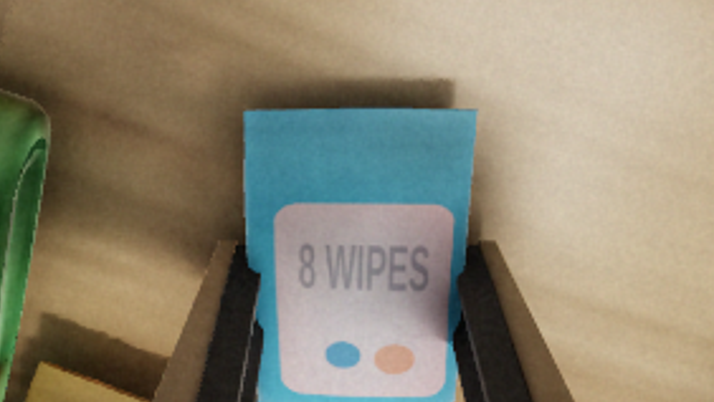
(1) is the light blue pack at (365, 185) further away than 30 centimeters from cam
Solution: no
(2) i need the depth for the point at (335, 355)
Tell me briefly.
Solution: Around 17.3 centimeters.
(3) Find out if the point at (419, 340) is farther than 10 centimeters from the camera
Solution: yes
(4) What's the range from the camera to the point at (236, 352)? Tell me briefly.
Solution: Estimated at 14.0 centimeters.
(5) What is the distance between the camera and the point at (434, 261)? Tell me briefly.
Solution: Around 15.9 centimeters.
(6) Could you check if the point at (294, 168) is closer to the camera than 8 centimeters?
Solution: no
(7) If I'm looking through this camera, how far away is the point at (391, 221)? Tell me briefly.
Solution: That's 15.3 centimeters.
